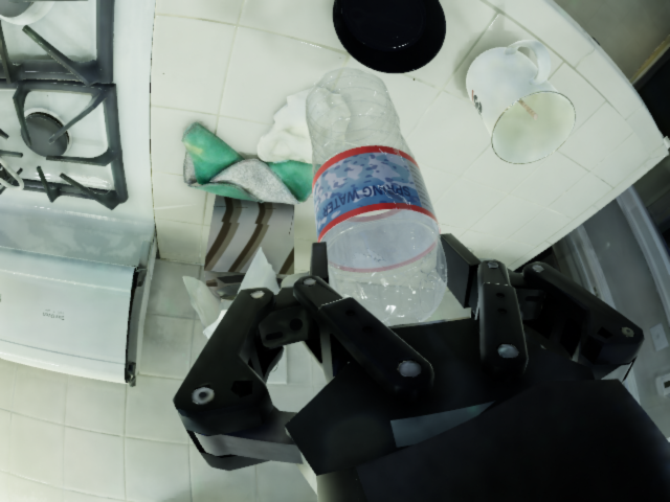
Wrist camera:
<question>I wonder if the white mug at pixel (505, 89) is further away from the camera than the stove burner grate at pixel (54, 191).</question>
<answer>No.</answer>
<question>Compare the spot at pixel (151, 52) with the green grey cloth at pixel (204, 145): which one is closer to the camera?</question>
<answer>The spot at pixel (151, 52).</answer>
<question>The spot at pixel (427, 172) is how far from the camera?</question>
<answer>Approx. 45.1 cm.</answer>
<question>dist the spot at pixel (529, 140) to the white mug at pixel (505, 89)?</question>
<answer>Approx. 7.9 cm.</answer>
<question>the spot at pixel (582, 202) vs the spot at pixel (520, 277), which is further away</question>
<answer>The spot at pixel (582, 202).</answer>
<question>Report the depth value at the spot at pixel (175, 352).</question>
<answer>Approx. 52.8 cm.</answer>
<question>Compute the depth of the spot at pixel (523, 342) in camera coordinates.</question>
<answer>Approx. 7.7 cm.</answer>
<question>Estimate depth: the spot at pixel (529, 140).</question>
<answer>Approx. 29.8 cm.</answer>
